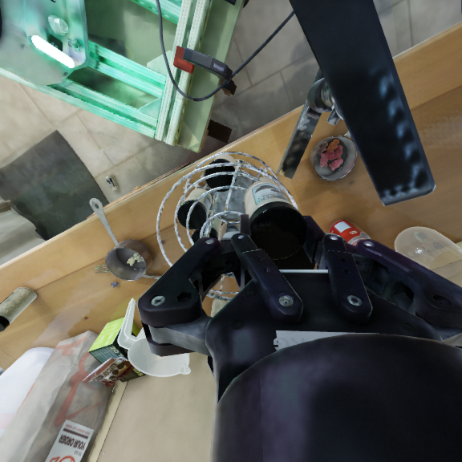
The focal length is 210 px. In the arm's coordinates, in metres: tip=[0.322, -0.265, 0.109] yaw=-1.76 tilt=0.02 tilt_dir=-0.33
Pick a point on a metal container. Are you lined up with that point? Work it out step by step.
Metal container: pixel (117, 257)
Going straight down, the gripper lands at: (264, 201)
Error right in the image ≈ -0.301 m
Error up in the image ≈ -0.188 m
Image right, in the arm's axes = (cos(yaw), sin(yaw)) = (cos(-1.76), sin(-1.76)) = (-0.188, -0.982)
Image up, in the arm's axes = (-sin(yaw), cos(yaw)) = (0.982, -0.188)
Move = error right × image right + error up × image up = -0.301 × (-0.188, -0.982) + (-0.188) × (0.982, -0.188) = (-0.128, 0.331) m
Goal = tip + move = (0.322, -0.265) + (-0.128, 0.331) = (0.194, 0.066) m
Distance to move = √((-0.128)² + 0.331²) = 0.355 m
Lined up (within 0.02 m)? 0.355 ≥ 0.02, so no
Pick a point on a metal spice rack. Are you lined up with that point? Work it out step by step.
Metal spice rack: pixel (231, 198)
Going straight down, the gripper lands at: (264, 201)
Error right in the image ≈ -0.043 m
Error up in the image ≈ -0.045 m
Image right, in the arm's axes = (cos(yaw), sin(yaw)) = (cos(-1.76), sin(-1.76)) = (-0.188, -0.982)
Image up, in the arm's axes = (-sin(yaw), cos(yaw)) = (0.982, -0.188)
Move = error right × image right + error up × image up = -0.043 × (-0.188, -0.982) + (-0.045) × (0.982, -0.188) = (-0.036, 0.051) m
Goal = tip + move = (0.322, -0.265) + (-0.036, 0.051) = (0.286, -0.214) m
Distance to move = √((-0.036)² + 0.051²) = 0.062 m
Lined up (within 0.02 m)? 0.062 ≥ 0.02, so no
